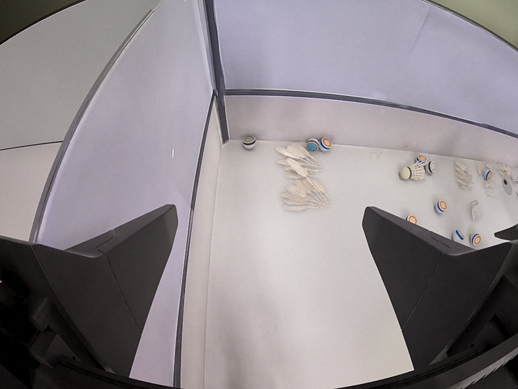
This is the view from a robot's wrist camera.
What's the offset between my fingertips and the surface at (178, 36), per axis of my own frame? 8.8 cm left, 11.6 cm up, 16.3 cm forward.
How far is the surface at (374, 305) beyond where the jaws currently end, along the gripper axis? 16.2 cm.
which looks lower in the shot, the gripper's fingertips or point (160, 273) Point (160, 273).
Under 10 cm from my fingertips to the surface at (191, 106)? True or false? False.
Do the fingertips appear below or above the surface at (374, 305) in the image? Above.
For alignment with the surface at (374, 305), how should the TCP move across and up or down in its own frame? 20.0 cm right, 27.7 cm down.
